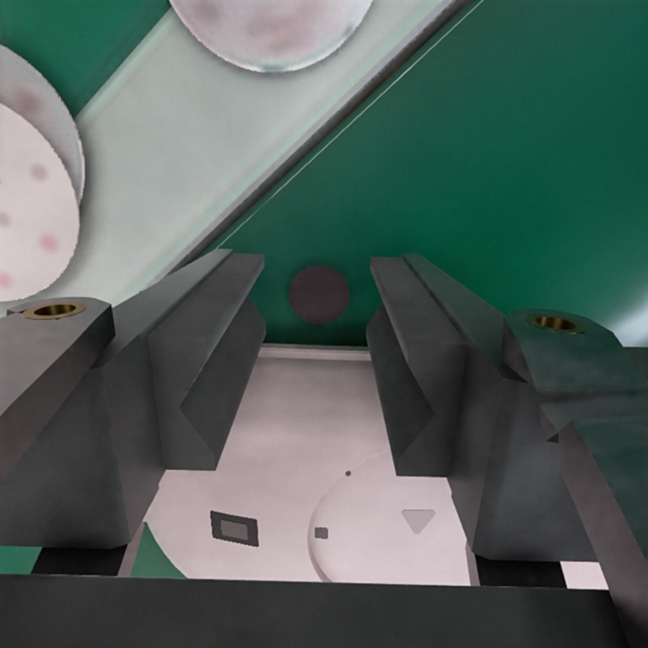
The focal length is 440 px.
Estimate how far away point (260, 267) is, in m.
0.103
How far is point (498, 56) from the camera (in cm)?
10.8
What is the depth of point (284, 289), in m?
0.128
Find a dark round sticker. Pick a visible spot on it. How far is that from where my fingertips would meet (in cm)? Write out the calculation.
Where the fingertips would meet: at (316, 297), depth ≈ 11.2 cm
Dark round sticker: at (331, 294), depth ≈ 12.6 cm
Forward = object depth - fingertip depth = 12.6 - 11.2 = 1.4 cm
Right of the fingertips ≈ 0.4 cm
Down from the fingertips ≈ -0.2 cm
Distance = √(forward² + right² + down²) = √(1.4² + 0.4² + (-0.2)²) = 1.5 cm
